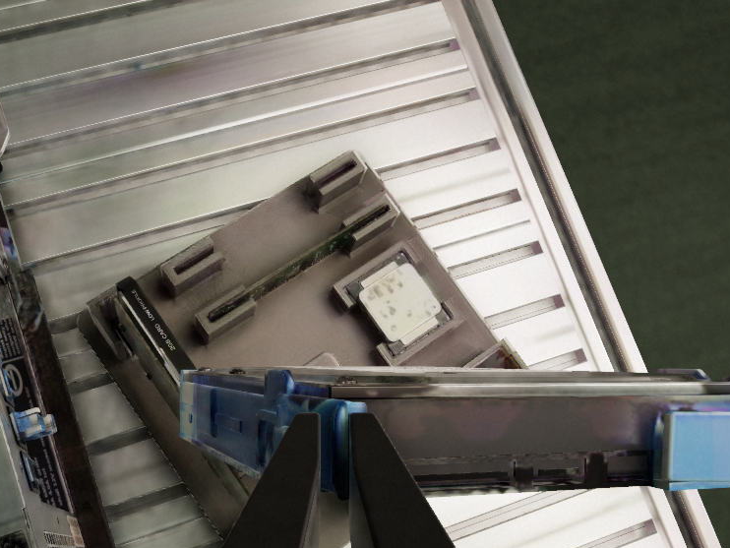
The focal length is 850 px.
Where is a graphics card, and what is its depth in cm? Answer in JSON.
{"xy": [163, 356], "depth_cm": 44.3}
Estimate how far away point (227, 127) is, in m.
0.567
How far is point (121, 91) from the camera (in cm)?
56.1
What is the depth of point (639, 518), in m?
0.550
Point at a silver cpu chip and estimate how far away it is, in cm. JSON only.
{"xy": [419, 311], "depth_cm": 53.4}
